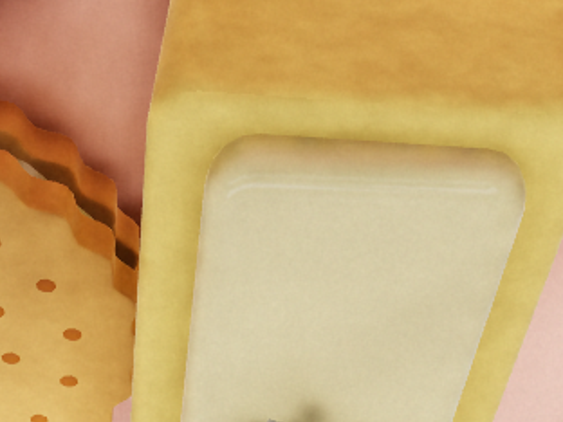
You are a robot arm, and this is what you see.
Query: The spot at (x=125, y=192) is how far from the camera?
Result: 0.128 metres
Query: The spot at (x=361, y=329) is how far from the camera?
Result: 0.102 metres
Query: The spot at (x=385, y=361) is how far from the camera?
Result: 0.105 metres
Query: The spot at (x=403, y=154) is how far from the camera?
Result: 0.092 metres
